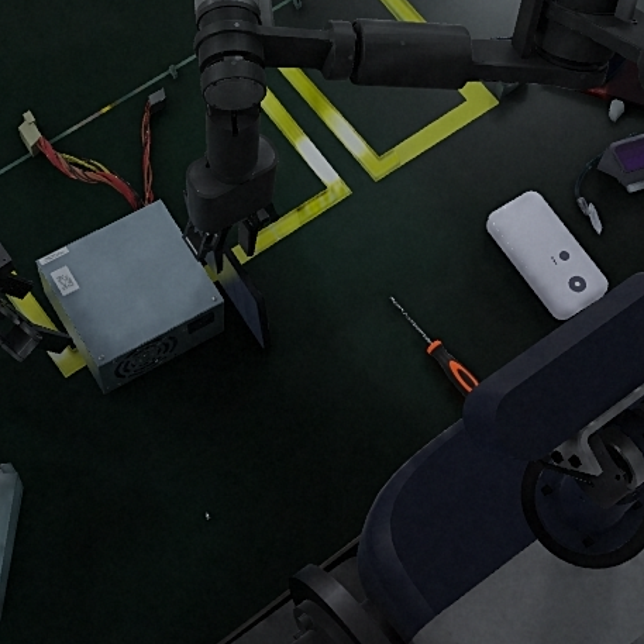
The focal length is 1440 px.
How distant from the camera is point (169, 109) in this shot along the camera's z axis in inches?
68.39

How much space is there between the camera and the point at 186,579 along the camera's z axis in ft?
5.00

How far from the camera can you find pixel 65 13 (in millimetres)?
1779

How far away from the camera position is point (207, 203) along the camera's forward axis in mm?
1368

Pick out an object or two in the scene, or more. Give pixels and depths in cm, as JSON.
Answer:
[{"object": "white rounded box", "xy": [562, 272], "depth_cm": 165.7}, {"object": "grey power supply", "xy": [119, 271], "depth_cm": 155.9}, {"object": "blue-grey phone", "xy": [250, 303], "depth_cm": 157.1}]

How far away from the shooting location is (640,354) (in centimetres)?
80.4

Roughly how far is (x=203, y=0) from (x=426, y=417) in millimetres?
569

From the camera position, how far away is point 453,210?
170.9 centimetres

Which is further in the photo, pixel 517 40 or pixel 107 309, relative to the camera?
pixel 107 309

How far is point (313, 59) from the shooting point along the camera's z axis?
1.28 metres

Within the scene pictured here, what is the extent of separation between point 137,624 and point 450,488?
2.194ft

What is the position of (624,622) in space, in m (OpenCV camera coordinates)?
(0.190, 0.188, 0.902)

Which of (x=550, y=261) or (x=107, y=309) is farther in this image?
(x=550, y=261)

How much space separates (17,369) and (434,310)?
471 mm

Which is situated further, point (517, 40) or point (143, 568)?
point (143, 568)

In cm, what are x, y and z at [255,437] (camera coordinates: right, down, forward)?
(-7.2, 12.6, 158.8)

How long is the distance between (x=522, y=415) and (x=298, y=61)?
0.59 meters

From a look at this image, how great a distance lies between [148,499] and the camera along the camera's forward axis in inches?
61.20
